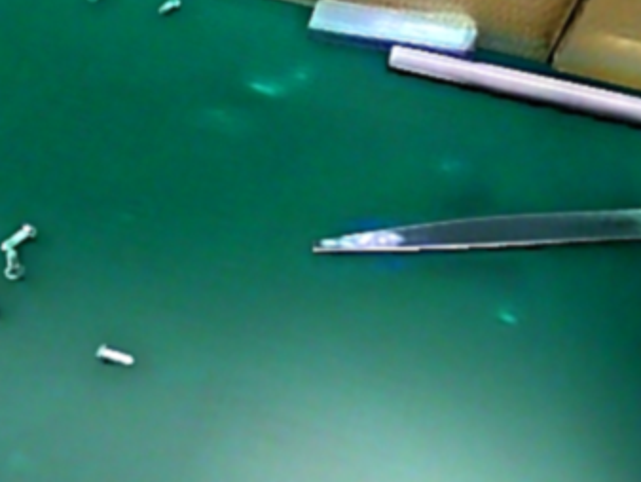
Is the camera more than 200 mm away from the spot at pixel (571, 160)? Return a boolean.
false

In three-dimensional space, how far apart are the small pale rectangular strip located at (351, 23) and the spot at pixel (571, 160)?
approx. 77 mm

Camera-to-white pen located at (478, 76) range?
approx. 158 mm

Distance from camera: which is greater, the spot at pixel (495, 319) or the small pale rectangular strip located at (351, 23)?
the small pale rectangular strip located at (351, 23)

Are the camera and the spot at pixel (404, 97) separated by more than 90 mm? Return a boolean.
true

Estimate the camera's range to the spot at pixel (473, 29).
approx. 168 mm

